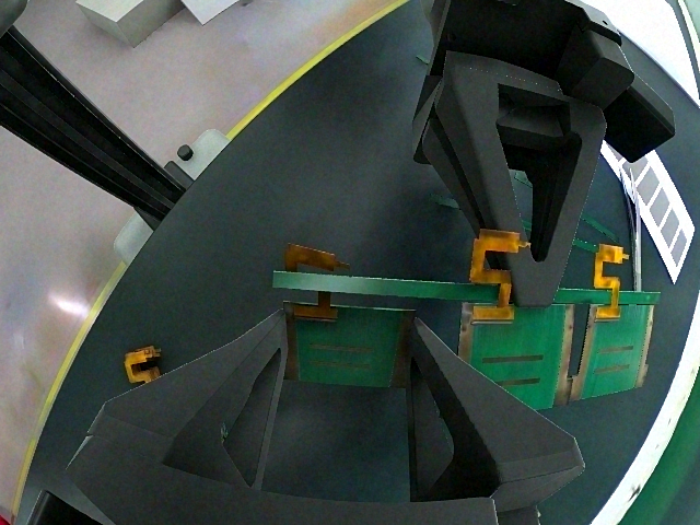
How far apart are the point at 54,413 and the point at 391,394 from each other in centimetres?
26.3

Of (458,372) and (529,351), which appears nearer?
(458,372)

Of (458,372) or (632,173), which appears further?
(632,173)

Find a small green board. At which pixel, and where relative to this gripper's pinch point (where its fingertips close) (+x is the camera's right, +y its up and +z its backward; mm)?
(321, 337), offset (-10, -3, 4)

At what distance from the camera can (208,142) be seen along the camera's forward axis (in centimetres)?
77.5

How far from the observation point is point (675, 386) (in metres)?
0.162

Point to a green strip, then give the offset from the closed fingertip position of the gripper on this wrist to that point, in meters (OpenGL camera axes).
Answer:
(354, 283), offset (0.002, 0.018, 0.021)

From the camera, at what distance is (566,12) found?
0.214ft

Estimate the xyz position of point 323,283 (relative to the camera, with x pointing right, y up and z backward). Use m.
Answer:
(-0.008, -0.006, -0.095)

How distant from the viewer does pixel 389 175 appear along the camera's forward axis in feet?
0.607

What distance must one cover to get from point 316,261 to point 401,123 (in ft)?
0.461

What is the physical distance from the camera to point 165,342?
16.5 centimetres

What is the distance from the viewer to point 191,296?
17.0cm

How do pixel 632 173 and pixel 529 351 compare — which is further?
pixel 632 173

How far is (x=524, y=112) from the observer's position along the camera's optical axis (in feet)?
0.299

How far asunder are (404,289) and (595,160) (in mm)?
86

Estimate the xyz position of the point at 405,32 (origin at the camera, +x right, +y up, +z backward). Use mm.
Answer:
(45, 190, -208)

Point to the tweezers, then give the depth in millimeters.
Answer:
(634,235), 182 millimeters

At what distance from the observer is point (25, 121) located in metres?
0.219

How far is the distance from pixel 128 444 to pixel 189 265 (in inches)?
6.00
